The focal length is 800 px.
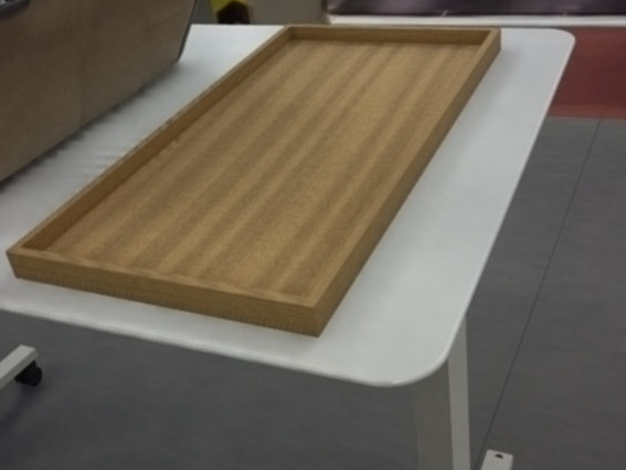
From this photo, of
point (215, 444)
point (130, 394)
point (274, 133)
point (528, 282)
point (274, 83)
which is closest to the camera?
point (274, 133)

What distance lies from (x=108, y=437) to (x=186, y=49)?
87.5 centimetres

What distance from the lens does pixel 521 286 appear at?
5.940ft

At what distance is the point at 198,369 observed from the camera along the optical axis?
5.616 feet

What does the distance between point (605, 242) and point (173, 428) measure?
1.09 meters

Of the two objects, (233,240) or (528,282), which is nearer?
(233,240)

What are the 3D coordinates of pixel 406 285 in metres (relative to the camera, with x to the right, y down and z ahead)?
(0.064, 0.035, 0.550)

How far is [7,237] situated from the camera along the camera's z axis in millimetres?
676

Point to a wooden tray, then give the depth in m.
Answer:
(285, 303), 0.511 m

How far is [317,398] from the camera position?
159.2 centimetres

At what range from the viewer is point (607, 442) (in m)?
1.41

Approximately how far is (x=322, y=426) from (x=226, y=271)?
3.314 feet

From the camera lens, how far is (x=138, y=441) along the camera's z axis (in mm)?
1554

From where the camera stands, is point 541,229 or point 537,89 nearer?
point 537,89

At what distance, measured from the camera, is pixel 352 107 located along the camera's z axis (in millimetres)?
787

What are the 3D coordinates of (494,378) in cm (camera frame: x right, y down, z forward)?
(35.5, 28.1, 157.6)

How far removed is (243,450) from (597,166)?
4.292 feet

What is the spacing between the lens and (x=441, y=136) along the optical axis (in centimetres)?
71.3
